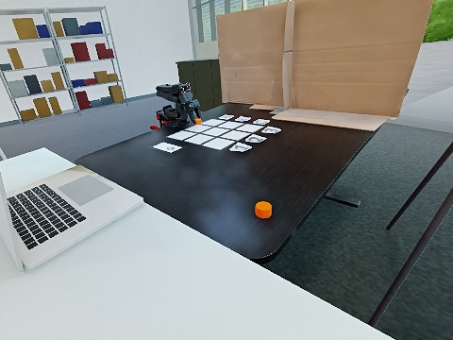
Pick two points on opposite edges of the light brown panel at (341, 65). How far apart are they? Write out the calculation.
True size ≈ 83.2 cm
Edges: (220, 65), (414, 65)
Size in the image = 414 - 220 = 194 px
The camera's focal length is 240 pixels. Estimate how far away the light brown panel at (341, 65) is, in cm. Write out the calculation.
Distance = focal length · true size / size in the image = 240 · 83.2 / 194 = 102.9 cm
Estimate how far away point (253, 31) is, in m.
1.164
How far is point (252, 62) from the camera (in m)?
1.240
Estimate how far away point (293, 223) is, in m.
0.470
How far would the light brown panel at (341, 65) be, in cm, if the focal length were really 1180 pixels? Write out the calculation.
Distance = focal length · true size / size in the image = 1180 · 83.2 / 194 = 506.1 cm
